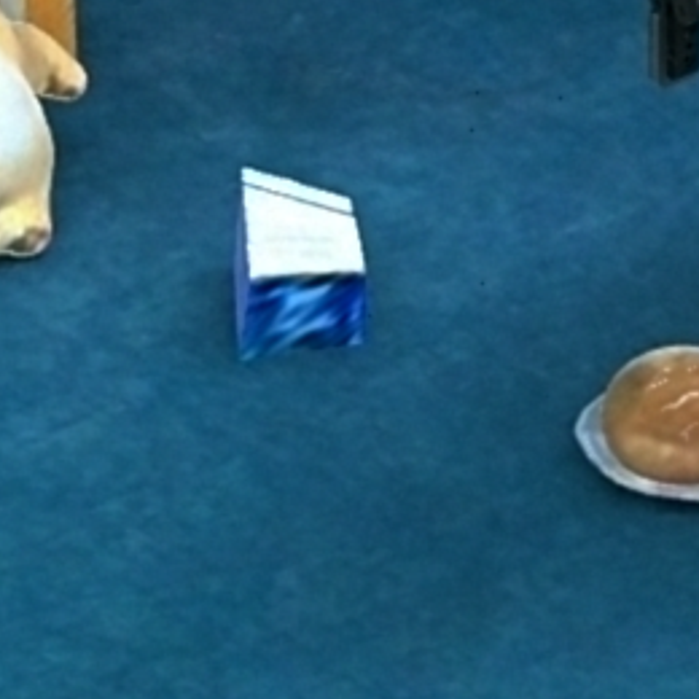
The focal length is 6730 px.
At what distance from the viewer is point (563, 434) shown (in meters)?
3.08

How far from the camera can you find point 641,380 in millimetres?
3045

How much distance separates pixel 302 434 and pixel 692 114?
0.31 m

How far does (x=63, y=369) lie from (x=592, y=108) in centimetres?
31.9

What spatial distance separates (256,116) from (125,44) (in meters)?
0.09

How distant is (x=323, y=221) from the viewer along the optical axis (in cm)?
313.4

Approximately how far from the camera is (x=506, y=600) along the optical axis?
299.1 centimetres

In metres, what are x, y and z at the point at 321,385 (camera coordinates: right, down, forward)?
(-0.013, 0.017, 3.114)

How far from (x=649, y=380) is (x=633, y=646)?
0.14m

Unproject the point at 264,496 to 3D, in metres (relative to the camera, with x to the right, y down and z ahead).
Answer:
(-0.038, 0.066, 3.052)

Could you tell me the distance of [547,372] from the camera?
3118 millimetres

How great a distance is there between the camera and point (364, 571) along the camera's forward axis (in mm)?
3009

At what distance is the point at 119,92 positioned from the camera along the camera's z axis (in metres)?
3.30

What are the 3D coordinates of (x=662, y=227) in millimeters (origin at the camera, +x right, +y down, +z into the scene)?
(149, -58, 3204)

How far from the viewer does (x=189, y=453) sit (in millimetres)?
3078

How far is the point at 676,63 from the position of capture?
2826 millimetres
